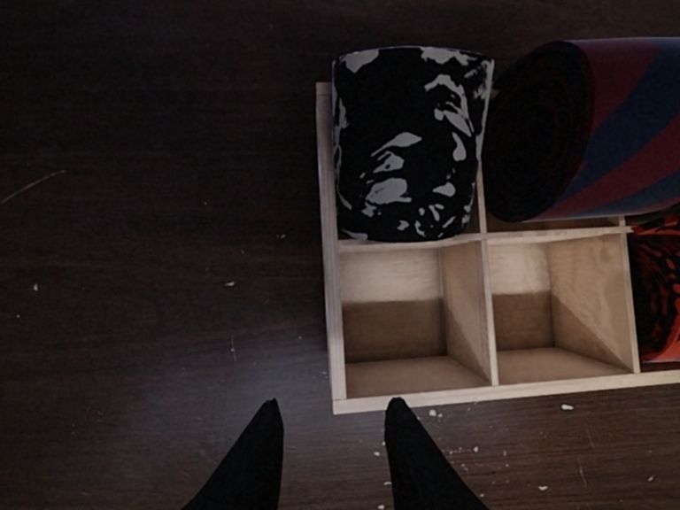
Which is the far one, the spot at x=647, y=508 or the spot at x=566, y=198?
The spot at x=647, y=508.
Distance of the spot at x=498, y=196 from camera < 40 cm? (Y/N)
Y.
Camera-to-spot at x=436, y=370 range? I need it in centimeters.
16.6 cm.
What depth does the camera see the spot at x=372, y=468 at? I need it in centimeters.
21.1 cm.
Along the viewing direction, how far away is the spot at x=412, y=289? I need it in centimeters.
19.2 cm.
